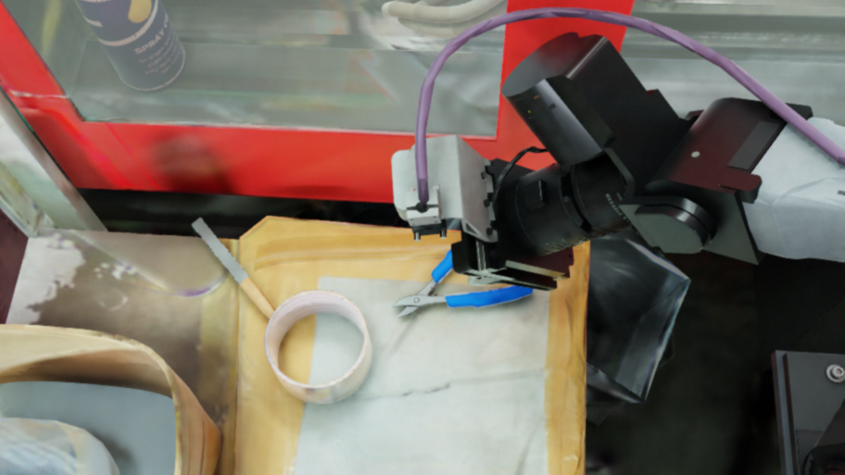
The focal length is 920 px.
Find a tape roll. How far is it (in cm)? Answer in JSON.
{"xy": [284, 321], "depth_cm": 80.9}
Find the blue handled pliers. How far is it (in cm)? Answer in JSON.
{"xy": [472, 300], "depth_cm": 81.5}
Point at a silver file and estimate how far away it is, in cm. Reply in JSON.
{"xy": [260, 302], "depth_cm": 82.5}
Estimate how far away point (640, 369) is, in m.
1.32
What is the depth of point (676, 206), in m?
0.50
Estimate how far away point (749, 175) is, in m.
0.47
